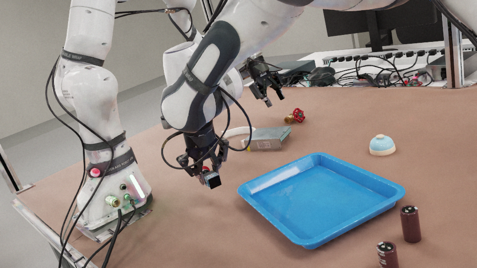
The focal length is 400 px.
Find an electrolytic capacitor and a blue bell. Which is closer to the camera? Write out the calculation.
Electrolytic capacitor: pixel (412, 216), depth ≈ 67.2 cm
Blue bell: pixel (379, 141), depth ≈ 102.2 cm
Compare the depths: 67.2 < 102.2
Closer to the camera: electrolytic capacitor
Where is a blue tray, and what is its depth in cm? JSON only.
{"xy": [339, 196], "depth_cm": 89.0}
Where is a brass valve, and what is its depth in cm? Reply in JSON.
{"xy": [286, 119], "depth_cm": 144.9}
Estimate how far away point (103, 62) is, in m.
1.074
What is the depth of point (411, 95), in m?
1.362
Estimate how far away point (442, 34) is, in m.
2.656
